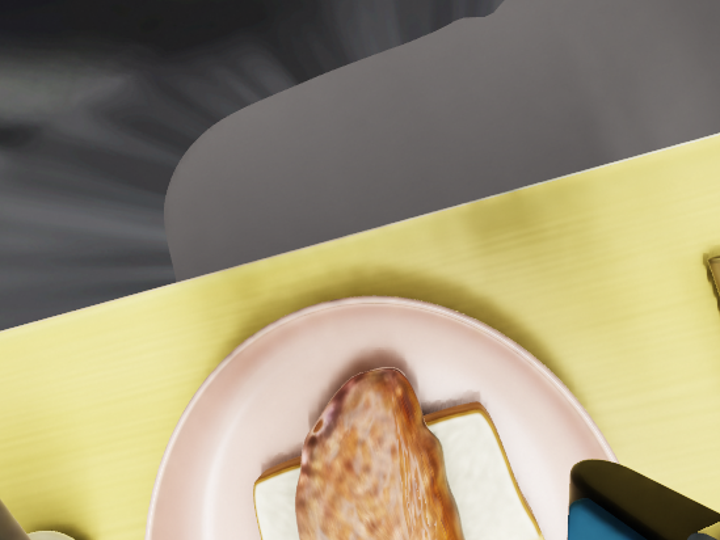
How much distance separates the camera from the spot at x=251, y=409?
About 278 mm.
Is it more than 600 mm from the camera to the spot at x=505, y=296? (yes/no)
No.
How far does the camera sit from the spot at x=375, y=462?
About 242 mm.
